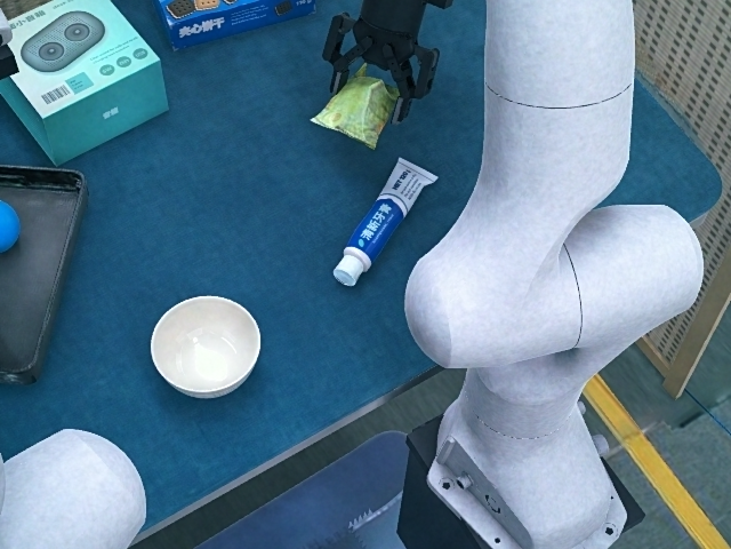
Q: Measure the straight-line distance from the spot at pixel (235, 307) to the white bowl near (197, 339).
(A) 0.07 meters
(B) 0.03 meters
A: A
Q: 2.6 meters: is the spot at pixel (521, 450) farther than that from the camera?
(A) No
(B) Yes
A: A
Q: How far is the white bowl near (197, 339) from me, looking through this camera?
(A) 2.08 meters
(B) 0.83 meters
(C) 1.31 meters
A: C
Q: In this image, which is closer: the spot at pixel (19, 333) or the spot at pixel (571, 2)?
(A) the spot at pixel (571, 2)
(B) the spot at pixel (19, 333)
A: A
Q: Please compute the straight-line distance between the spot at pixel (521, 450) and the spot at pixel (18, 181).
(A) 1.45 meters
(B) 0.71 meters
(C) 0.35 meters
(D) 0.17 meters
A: B
